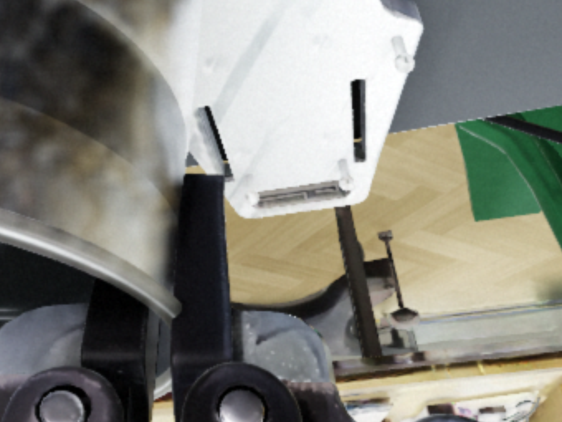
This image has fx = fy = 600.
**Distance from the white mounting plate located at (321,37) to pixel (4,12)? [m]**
about 0.326 m

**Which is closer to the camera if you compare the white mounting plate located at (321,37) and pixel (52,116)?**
pixel (52,116)

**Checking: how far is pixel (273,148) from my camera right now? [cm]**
about 46.8 cm

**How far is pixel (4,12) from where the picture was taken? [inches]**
about 2.6 in

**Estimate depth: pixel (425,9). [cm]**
about 39.4 cm

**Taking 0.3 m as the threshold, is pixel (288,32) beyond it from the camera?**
yes

